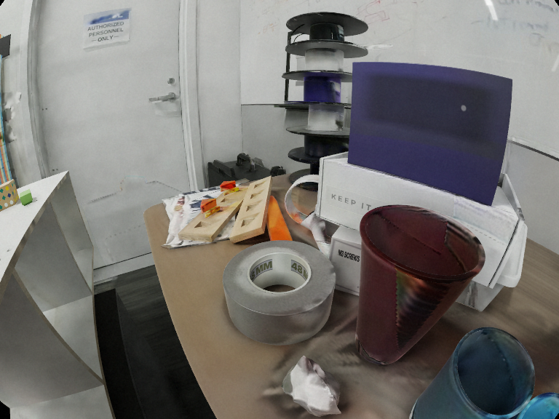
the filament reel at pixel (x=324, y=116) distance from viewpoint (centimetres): 52.2
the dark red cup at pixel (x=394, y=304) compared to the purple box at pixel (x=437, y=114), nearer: dark red cup
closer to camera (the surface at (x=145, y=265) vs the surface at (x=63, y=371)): surface at (x=63, y=371)
